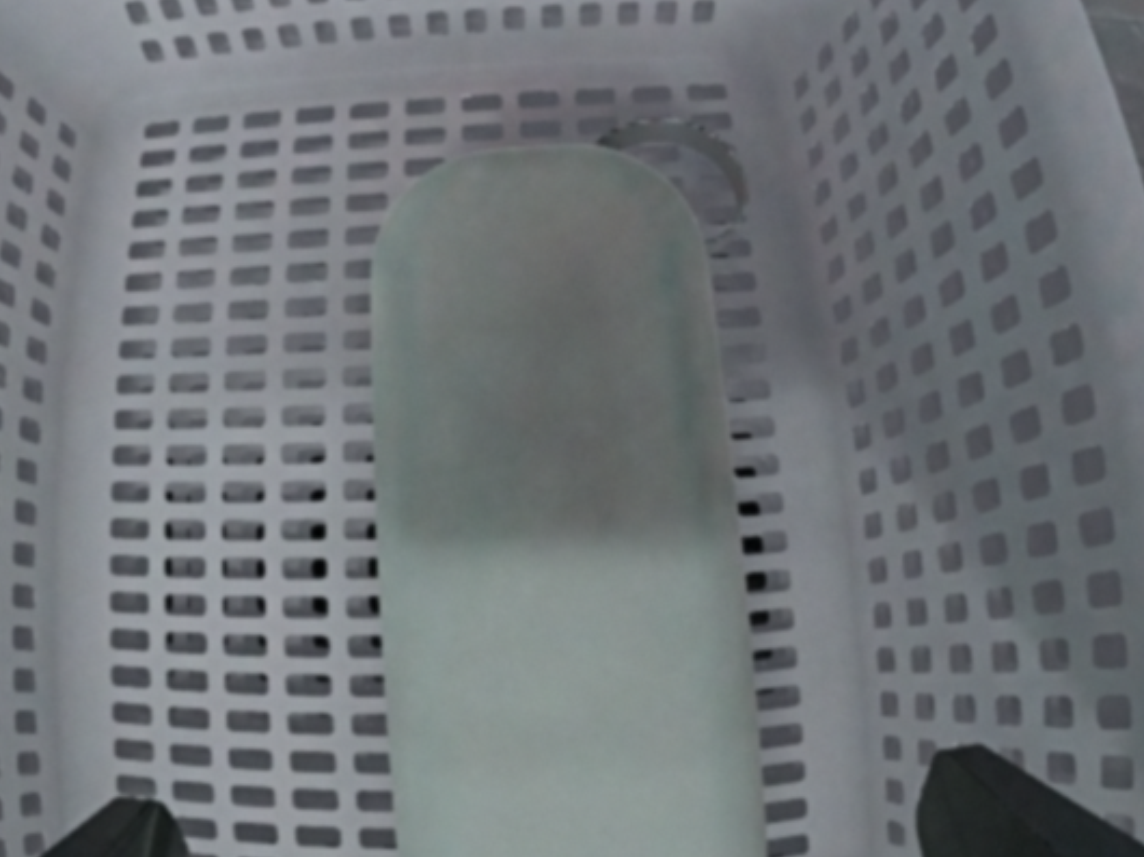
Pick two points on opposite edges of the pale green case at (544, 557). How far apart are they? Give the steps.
Physical span ≈ 7.2 cm
Opposite edges: (378, 562), (742, 552)
Apparent span = √((742 − 378)² + (562 − 552)²) = 364 px
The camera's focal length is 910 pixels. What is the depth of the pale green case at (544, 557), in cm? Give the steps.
Depth = focal length × physical span / apparent span = 910 × 7.2 / 364 = 18.0 cm
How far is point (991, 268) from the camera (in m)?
0.16
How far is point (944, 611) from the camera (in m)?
0.17
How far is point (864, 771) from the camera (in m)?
0.19
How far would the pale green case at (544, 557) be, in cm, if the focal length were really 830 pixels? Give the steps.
Depth = focal length × physical span / apparent span = 830 × 7.2 / 364 = 16.4 cm
